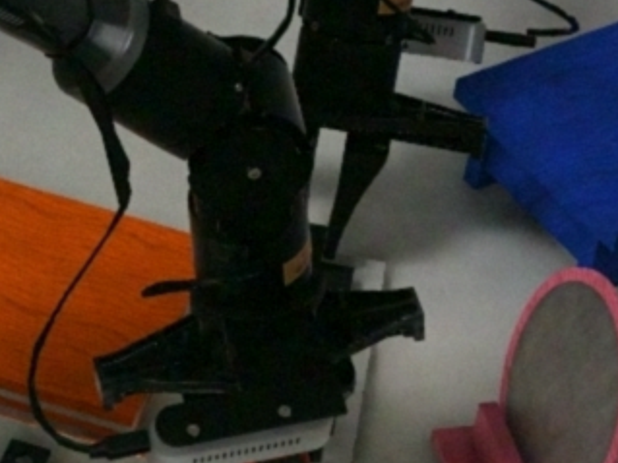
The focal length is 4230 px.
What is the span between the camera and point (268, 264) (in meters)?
2.010

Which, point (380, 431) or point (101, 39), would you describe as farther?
point (380, 431)

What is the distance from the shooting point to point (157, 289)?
2004mm

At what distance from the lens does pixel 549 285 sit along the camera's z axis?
2248mm

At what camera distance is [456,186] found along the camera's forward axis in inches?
96.69

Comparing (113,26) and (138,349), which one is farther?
(138,349)

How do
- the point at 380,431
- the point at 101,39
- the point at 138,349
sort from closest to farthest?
the point at 101,39, the point at 138,349, the point at 380,431

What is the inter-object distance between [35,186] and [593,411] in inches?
15.35

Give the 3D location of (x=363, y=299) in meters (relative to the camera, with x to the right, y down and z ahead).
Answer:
(0.027, 0.034, 2.102)

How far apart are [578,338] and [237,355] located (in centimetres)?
26.6

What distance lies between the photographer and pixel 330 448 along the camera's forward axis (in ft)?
7.430

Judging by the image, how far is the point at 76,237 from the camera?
2.347 meters

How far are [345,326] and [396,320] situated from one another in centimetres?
2.5

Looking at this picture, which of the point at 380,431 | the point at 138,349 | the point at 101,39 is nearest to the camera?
the point at 101,39

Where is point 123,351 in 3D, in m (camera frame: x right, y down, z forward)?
(-0.091, 0.059, 2.080)

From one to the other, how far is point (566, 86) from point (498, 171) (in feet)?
0.205

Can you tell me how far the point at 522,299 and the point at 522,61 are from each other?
14.8 centimetres

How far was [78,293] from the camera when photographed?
231.2 cm

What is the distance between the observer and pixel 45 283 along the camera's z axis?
91.13 inches

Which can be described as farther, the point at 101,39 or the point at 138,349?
the point at 138,349

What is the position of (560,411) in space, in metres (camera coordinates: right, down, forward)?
(0.132, 0.094, 2.221)

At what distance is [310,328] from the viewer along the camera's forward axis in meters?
2.026

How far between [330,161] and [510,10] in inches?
7.71
